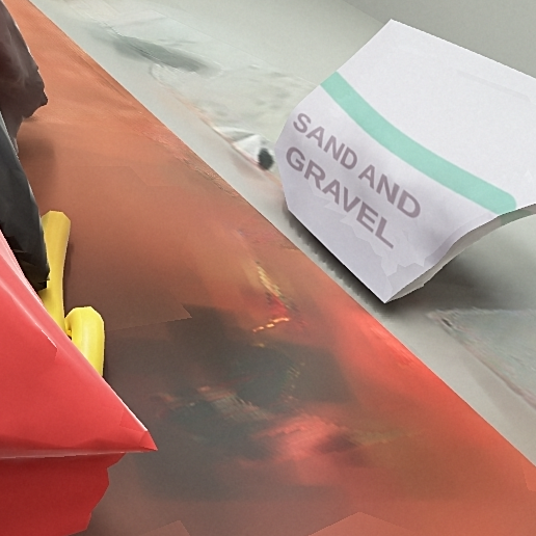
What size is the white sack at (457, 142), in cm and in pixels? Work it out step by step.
Actual size ~ 39.1 cm
Endpoints: (334, 255), (530, 76)
Size in the image = sqrt((530 - 334)**2 + (255 - 76)**2) = 265 px
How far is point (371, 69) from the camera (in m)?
1.016
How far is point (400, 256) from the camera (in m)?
0.879
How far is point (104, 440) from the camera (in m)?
0.164
